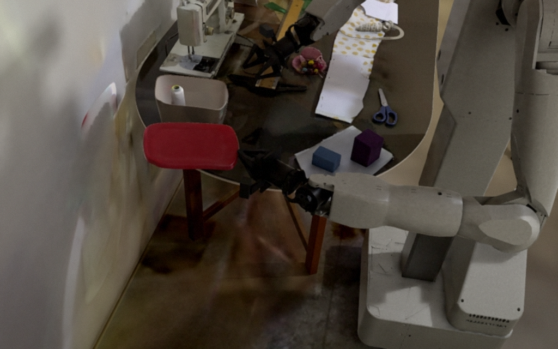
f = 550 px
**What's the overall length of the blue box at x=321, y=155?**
Approximately 0.08 m

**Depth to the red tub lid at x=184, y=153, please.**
Approximately 1.29 m

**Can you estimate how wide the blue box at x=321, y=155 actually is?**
Approximately 0.06 m

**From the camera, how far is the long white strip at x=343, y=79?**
Approximately 1.87 m

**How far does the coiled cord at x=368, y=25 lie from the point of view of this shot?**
Approximately 2.10 m

